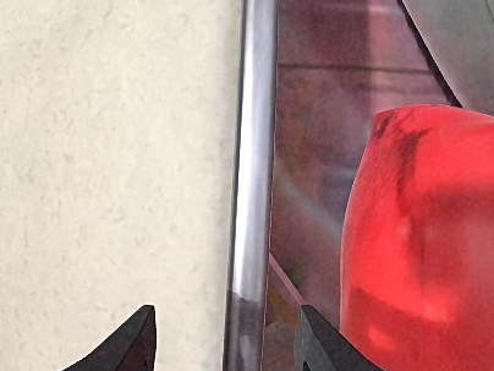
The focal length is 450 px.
For alignment with pixel (121, 300), would you move the gripper left or right?
Answer: Aligning the TCP with pixel (121, 300) requires a shift to the left.
How far in the gripper's pointing direction does pixel (121, 300) lie beyond the fingertips? Measure in cm.
Answer: Projected onto the approach axis, the distance from the fingertips to pixel (121, 300) comes to 5.1 cm.
